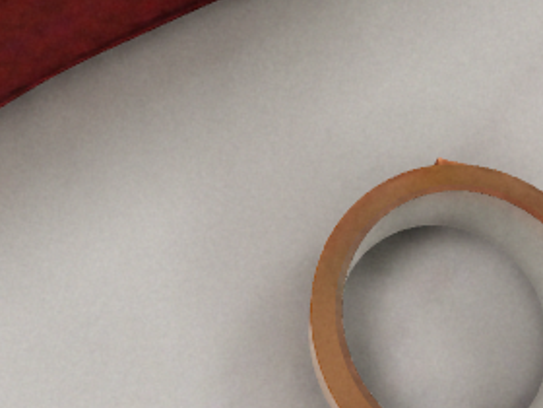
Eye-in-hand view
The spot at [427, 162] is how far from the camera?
Maybe 9.7in.
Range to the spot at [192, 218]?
I'd estimate 9.6in.
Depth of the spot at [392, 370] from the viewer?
The camera is 8.8in from the spot at [392, 370].
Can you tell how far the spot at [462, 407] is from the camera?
Around 8.6in.
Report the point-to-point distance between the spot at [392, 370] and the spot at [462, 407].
I get 1.0in.
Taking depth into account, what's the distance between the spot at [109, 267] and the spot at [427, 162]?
Somewhere around 5.0in.
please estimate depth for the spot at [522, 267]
Close to 9.0in.
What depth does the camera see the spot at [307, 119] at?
Estimated at 10.0in.
